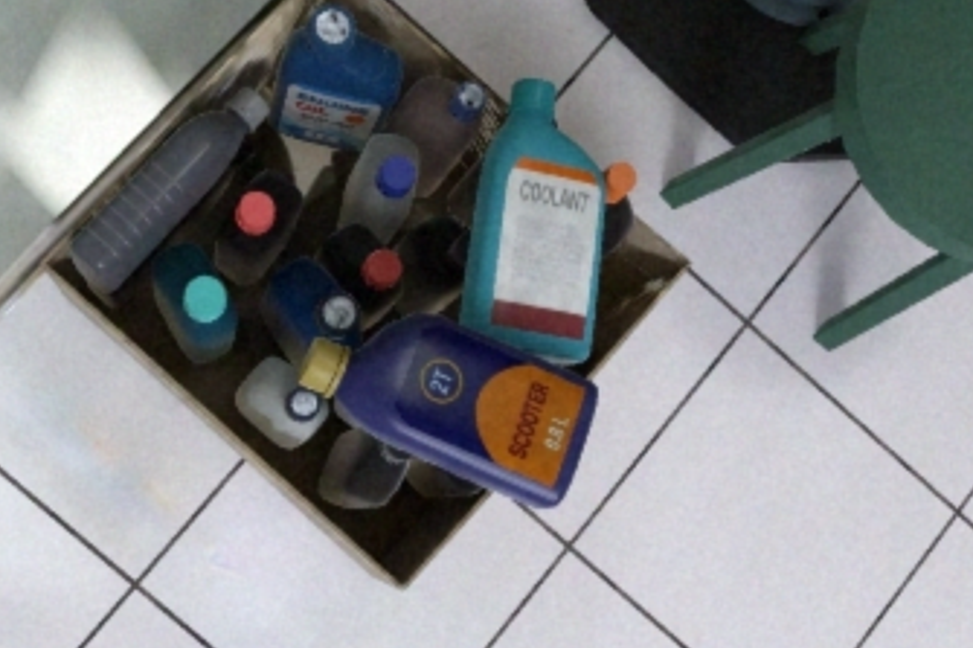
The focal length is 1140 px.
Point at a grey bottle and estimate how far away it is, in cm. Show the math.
Position in the image: (181, 184)
Edges: (83, 275), (237, 110)
Size in pixels = sqrt((237 - 83)^2 + (275 - 110)^2) = 226 px
Physical size: about 19.7 cm
Distance = focal length * physical size / size in pixels = 1140 * 19.7 / 226 = 99.4 cm
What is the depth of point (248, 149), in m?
1.093
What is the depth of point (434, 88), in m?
0.987
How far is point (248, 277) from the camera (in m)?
1.076
